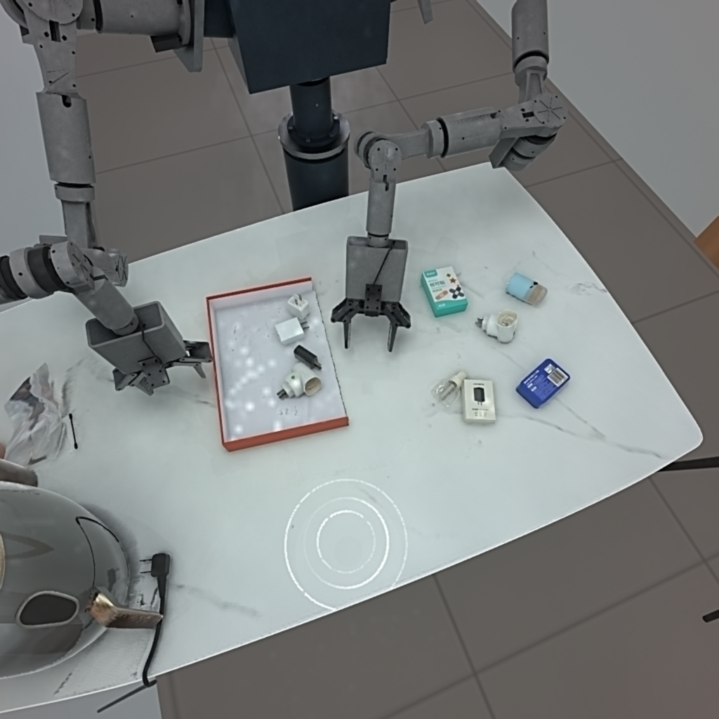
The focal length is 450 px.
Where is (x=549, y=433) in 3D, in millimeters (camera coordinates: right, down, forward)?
(349, 136, 827)

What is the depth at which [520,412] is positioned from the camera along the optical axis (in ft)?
2.772

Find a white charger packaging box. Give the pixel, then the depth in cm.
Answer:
(479,410), 82.0 cm

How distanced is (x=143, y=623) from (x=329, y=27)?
98.6 centimetres

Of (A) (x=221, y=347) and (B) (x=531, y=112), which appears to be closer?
(B) (x=531, y=112)

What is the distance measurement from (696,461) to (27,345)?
1.662 m

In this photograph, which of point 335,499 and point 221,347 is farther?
point 221,347

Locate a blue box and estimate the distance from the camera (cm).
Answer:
[533, 389], 83.2 cm

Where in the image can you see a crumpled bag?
(31, 423)

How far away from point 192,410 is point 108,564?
28.9 centimetres

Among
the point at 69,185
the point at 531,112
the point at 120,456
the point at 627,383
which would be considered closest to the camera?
the point at 69,185

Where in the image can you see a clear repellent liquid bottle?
[444, 387]

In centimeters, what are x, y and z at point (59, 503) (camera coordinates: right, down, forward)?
(-41.4, 19.9, 62.1)

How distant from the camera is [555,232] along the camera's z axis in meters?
1.043

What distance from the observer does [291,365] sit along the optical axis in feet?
2.897

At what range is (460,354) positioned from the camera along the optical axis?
2.949 ft

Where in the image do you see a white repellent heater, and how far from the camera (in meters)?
(504, 326), 0.875 meters

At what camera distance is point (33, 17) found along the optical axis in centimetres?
56.6

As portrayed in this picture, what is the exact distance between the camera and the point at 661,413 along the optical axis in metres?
0.846

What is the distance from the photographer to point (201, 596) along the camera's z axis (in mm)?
704

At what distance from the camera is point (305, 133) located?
984 millimetres

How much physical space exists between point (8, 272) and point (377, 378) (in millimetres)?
587

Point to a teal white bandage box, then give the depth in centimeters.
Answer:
(447, 284), 93.8 centimeters
